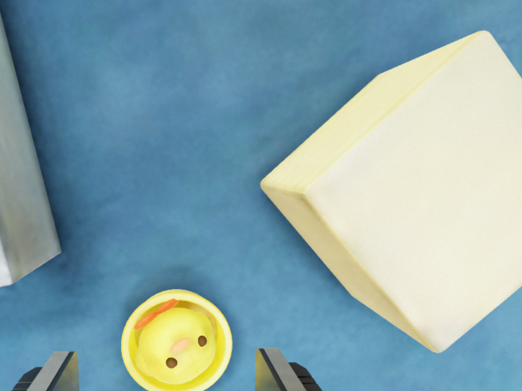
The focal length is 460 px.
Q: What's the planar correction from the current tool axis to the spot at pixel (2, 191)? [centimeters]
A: left: 5.3cm, then up: 6.1cm
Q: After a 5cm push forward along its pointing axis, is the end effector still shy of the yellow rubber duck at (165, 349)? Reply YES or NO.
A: NO
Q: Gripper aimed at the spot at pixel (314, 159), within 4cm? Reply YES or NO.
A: NO
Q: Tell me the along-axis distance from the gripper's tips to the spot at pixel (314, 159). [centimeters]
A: 1.8cm
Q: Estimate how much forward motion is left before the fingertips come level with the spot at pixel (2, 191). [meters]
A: 0.012m
